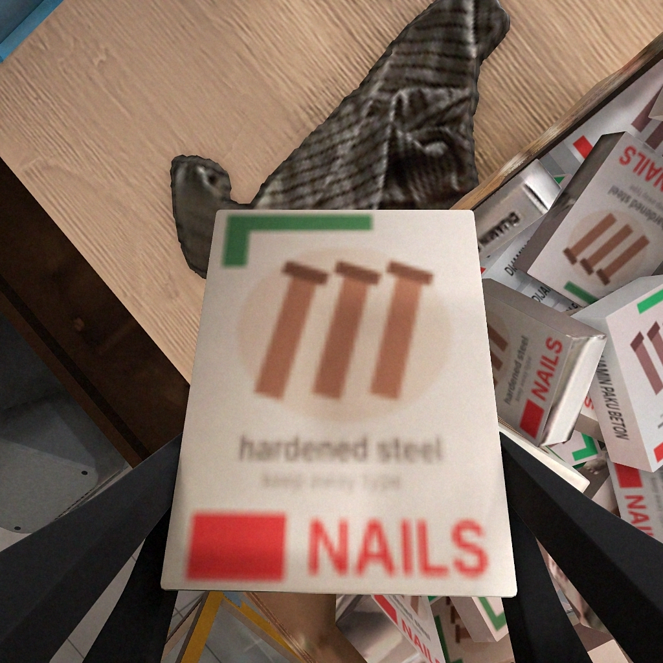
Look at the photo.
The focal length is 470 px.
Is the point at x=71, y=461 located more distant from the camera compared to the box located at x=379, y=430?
yes
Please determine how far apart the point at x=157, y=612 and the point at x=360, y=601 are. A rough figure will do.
around 18 centimetres
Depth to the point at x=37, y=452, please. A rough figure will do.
around 85 centimetres
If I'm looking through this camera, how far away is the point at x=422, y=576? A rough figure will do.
around 9 centimetres
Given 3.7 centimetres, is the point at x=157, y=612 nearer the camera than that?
no
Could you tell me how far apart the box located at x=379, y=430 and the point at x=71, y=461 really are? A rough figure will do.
around 95 centimetres
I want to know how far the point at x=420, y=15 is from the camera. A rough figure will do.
around 40 centimetres
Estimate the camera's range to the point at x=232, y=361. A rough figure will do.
around 11 centimetres
